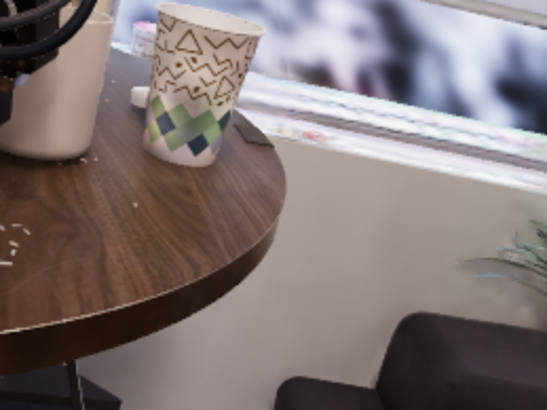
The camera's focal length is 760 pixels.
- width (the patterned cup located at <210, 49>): 69 mm.
